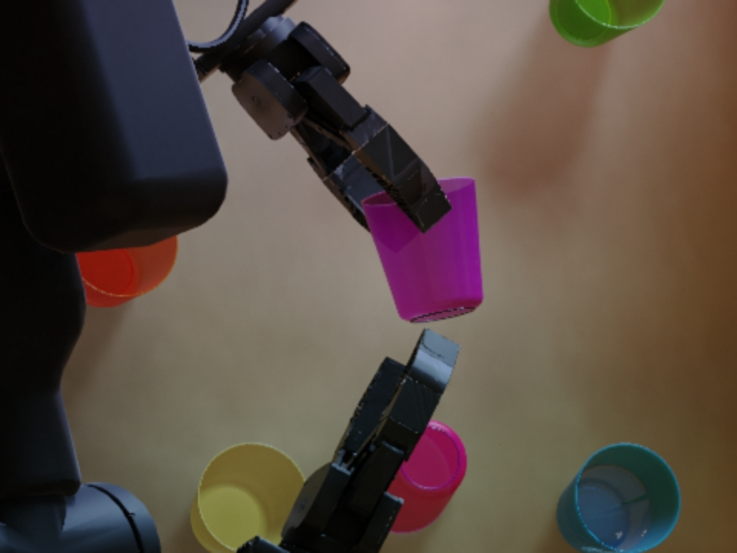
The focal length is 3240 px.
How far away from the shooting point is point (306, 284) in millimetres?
2342

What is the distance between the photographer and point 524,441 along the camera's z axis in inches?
92.66

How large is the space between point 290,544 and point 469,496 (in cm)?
29.1

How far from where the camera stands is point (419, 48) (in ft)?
7.893

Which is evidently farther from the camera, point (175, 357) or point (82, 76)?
point (175, 357)

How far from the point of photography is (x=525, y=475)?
92.44 inches

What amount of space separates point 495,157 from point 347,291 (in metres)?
0.156

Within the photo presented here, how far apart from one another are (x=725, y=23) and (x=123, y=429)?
568 millimetres

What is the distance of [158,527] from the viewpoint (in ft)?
7.459

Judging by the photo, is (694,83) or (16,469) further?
(694,83)

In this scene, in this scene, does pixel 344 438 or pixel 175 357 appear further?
pixel 175 357

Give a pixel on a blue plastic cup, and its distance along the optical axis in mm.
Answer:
(588,516), 2310 mm

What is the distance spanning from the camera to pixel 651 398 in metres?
2.385

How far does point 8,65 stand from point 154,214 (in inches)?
4.07

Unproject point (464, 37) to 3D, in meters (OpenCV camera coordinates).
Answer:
(0.072, -0.178, 2.417)

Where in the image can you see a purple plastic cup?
[450,275]

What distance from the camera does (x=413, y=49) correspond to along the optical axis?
7.889ft

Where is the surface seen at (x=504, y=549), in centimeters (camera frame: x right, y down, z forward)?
(9.8, 19.6, 233.1)

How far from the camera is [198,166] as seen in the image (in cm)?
164.3
